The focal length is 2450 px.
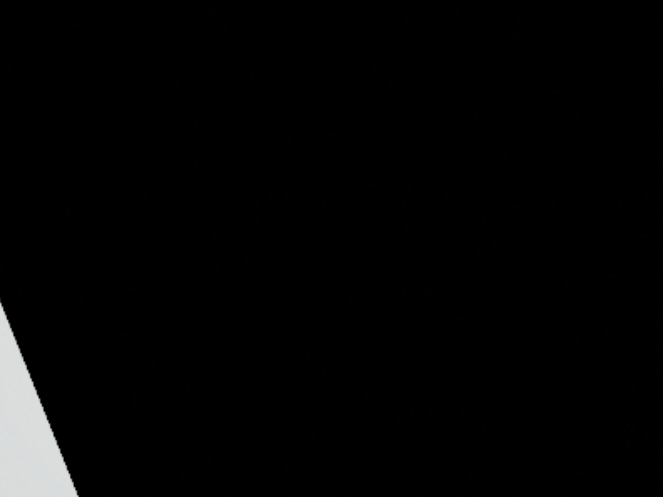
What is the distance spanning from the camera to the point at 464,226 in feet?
12.96

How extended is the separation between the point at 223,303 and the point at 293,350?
143 millimetres

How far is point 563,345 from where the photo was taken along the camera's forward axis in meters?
3.96

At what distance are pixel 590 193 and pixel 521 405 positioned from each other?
0.39 m

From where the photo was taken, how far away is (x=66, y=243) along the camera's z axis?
4.17m

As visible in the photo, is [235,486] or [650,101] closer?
[650,101]

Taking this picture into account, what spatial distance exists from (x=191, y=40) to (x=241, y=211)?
296 millimetres

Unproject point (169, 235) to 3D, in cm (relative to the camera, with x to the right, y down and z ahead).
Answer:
(-27.1, -2.3, 410.6)

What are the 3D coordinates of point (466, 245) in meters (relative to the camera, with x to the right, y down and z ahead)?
(0.218, -0.005, 3.960)

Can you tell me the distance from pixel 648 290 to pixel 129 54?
3.054 ft

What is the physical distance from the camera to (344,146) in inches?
156.26

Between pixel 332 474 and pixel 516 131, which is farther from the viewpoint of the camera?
pixel 332 474

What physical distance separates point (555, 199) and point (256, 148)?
1.640 feet

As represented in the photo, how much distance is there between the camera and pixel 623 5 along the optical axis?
376.8 centimetres

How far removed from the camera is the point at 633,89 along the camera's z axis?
380.4 cm

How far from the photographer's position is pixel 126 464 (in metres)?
4.26

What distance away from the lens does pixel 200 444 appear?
165.78 inches

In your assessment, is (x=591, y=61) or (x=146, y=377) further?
(x=146, y=377)

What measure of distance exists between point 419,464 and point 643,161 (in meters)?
0.66

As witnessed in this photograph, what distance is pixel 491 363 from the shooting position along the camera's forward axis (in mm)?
4011

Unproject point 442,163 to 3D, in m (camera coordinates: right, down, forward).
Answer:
(0.179, -0.137, 3.929)
